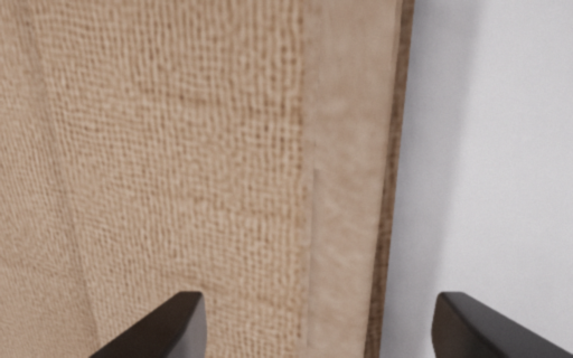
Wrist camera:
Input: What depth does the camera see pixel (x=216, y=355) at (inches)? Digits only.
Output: 6.5
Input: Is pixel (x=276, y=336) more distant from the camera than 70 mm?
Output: yes
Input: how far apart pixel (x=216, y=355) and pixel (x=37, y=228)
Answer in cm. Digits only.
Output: 8.8
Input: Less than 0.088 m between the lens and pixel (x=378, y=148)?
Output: no
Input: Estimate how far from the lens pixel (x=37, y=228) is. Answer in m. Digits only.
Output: 0.195
